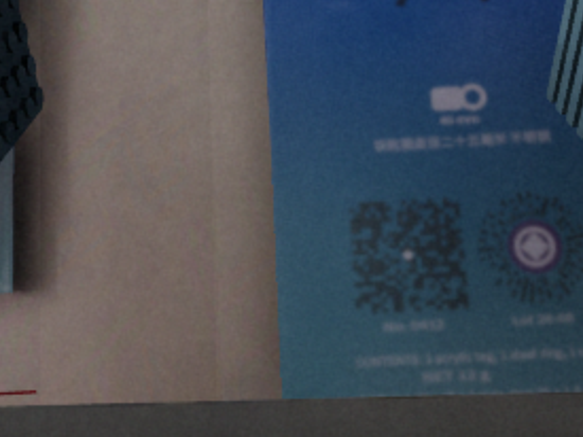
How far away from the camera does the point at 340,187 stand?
0.13 m

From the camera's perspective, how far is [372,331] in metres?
0.13

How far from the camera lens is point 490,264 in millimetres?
130

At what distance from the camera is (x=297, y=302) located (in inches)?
5.16

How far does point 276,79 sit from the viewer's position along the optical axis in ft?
0.45

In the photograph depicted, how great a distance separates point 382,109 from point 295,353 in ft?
0.18

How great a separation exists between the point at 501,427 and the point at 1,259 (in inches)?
5.41

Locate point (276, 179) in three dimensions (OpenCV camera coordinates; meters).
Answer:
(-0.003, -0.009, 0.135)

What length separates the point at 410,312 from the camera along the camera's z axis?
0.425 feet

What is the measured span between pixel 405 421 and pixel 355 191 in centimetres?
11.1

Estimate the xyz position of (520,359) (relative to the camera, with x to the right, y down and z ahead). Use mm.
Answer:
(46, 28, 127)

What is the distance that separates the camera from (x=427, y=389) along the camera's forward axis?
128mm

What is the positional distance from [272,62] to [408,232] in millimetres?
48

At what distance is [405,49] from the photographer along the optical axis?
13.7 centimetres

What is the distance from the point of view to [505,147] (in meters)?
0.13

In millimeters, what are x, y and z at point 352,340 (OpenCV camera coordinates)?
(13, 25, 130)
